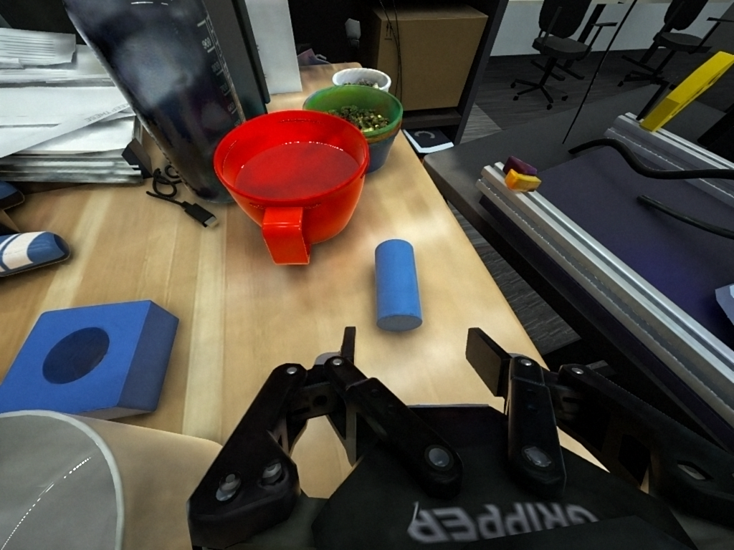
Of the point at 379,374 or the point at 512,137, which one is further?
the point at 512,137

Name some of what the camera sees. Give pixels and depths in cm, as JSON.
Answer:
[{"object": "small blue block", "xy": [396, 269], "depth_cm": 21.7}, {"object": "red bowl", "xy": [325, 174], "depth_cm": 26.6}]

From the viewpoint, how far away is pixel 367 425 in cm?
9.0

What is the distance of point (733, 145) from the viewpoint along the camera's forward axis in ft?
1.04

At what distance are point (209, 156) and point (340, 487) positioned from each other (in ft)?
0.97

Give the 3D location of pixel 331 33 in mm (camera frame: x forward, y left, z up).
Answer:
(1019, 142, 970)

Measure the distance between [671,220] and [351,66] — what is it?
585 millimetres

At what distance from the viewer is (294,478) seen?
6.2 centimetres

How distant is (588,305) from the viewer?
23.3 cm

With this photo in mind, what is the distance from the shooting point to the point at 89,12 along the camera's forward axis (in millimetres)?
165

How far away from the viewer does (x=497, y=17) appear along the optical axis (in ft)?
2.49

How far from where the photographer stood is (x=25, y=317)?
0.22 metres

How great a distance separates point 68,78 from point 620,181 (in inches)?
28.53

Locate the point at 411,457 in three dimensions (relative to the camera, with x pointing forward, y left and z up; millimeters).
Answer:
(63, -11, -45)

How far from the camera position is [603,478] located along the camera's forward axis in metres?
0.07

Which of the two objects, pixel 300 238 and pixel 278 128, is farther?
pixel 278 128

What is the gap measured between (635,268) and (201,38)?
43.2 centimetres

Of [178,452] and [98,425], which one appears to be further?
[178,452]
